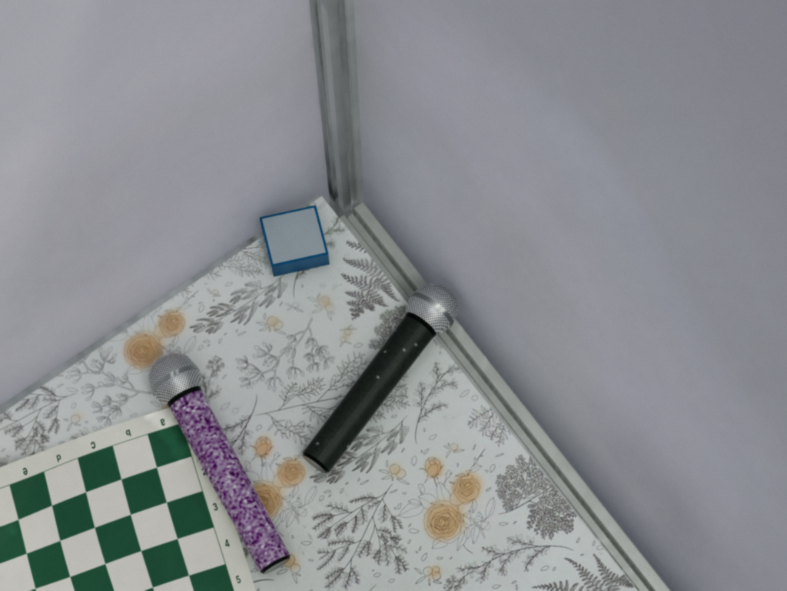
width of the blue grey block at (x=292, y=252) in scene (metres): 0.06
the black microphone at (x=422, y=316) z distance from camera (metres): 1.55
